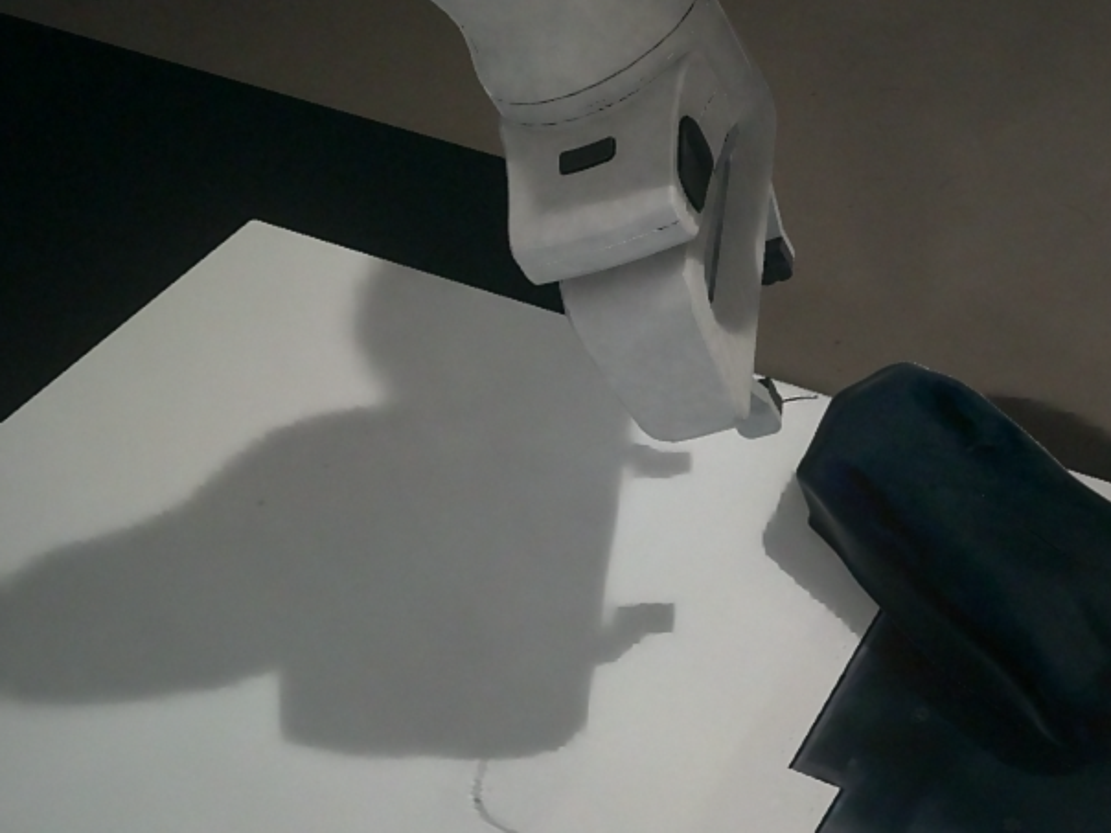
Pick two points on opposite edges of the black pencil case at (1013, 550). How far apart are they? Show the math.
Actual span ≈ 9.9 cm
Edge pixels: (930, 660), (1072, 475)
Apparent span = √((1072 − 930)² + (660 − 475)²) = 233 px
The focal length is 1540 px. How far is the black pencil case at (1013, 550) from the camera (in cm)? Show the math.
Distance from the camera = focal length × actual span ÷ apparent span = 1540 × 9.9 ÷ 233 = 65.4 cm
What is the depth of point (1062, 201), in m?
2.150
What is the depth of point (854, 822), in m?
0.599
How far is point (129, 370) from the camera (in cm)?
84.8
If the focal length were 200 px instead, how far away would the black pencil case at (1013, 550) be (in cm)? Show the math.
Distance from the camera = focal length × actual span ÷ apparent span = 200 × 9.9 ÷ 233 = 8.5 cm
